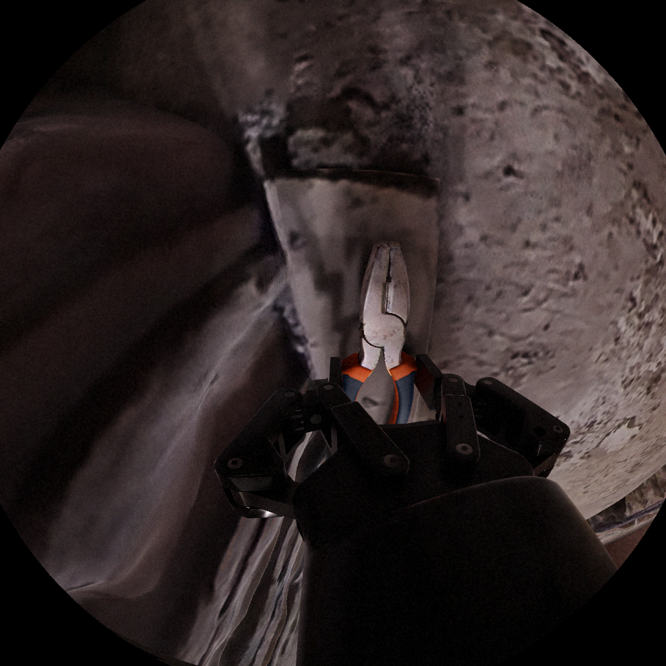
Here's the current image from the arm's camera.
larger camera distance the spot at (157, 207) or the spot at (203, 228) ... the spot at (203, 228)
the spot at (566, 165) distance from viewpoint ... 80 millimetres
the spot at (524, 248) depth estimate ... 119 millimetres
